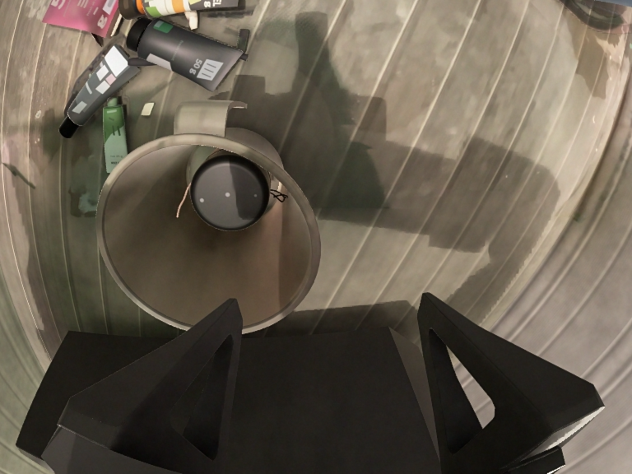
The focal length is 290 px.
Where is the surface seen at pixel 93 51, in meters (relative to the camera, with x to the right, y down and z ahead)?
(-0.230, -0.192, 0.187)

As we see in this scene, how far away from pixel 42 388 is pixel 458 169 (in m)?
0.609

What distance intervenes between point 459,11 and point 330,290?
0.377 meters

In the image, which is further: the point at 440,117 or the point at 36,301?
the point at 36,301

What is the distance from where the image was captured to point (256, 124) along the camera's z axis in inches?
10.20

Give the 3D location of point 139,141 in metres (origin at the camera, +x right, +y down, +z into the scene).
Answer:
(-0.184, -0.100, 0.247)

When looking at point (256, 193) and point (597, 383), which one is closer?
point (256, 193)

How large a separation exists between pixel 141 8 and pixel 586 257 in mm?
667

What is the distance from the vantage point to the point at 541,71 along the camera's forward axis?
24.4cm

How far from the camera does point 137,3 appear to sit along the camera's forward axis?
153 mm

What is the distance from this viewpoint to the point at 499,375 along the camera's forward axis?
51 millimetres

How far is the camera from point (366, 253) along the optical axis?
0.351 m

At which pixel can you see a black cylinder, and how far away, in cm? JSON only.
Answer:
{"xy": [227, 197], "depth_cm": 21.4}

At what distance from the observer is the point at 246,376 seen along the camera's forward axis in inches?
11.43

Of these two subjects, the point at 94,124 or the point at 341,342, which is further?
the point at 341,342

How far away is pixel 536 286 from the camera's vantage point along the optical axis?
41.3 centimetres

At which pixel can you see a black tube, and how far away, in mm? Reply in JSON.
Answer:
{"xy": [206, 58], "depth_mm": 203}

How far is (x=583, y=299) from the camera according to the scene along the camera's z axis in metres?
0.313

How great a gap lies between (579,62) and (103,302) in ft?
2.631
